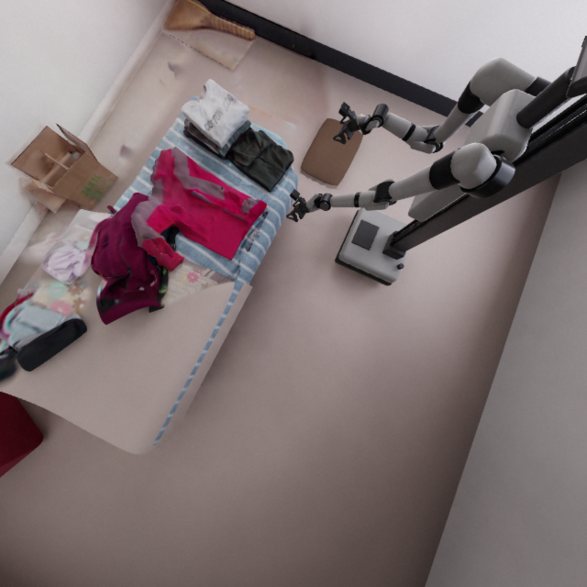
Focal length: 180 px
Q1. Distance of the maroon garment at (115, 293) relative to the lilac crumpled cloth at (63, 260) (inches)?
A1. 14 inches

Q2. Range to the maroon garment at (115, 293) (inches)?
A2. 35 inches

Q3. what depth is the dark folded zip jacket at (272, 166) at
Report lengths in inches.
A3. 43 inches

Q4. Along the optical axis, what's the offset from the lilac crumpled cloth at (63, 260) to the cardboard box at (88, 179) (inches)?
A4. 19 inches

